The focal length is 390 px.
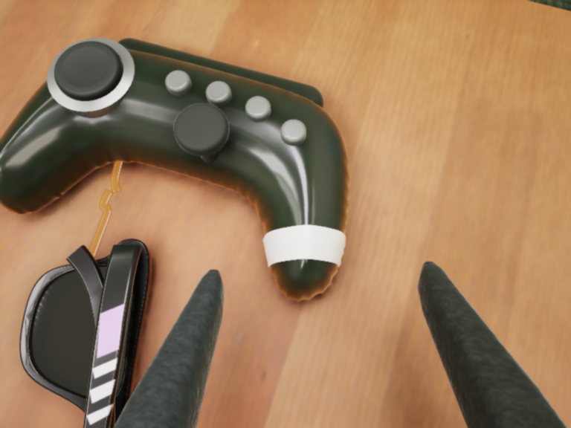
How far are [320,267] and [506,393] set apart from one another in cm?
8.0

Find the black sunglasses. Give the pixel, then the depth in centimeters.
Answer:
(78, 339), 16.6 centimeters

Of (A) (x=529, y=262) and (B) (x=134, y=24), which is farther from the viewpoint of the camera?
(B) (x=134, y=24)

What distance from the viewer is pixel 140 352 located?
6.63 inches

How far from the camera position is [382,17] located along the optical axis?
21.9 centimetres

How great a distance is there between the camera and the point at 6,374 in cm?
16.6

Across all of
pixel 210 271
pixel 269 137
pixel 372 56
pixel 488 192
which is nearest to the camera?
pixel 210 271

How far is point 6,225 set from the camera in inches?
7.26

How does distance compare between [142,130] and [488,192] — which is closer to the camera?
[142,130]

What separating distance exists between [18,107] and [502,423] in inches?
9.42

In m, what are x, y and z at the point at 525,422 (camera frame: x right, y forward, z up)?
(0.046, 0.076, -0.040)

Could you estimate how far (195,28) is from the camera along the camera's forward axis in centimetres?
21.6

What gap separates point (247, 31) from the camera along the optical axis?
8.50 inches

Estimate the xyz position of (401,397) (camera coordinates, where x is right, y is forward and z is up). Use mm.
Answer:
(48, 163, -76)

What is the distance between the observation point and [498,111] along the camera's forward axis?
0.662 feet

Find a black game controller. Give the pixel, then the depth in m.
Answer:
[236, 118], 0.163 m

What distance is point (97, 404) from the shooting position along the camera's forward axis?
0.14 metres

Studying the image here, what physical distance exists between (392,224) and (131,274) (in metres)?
0.12
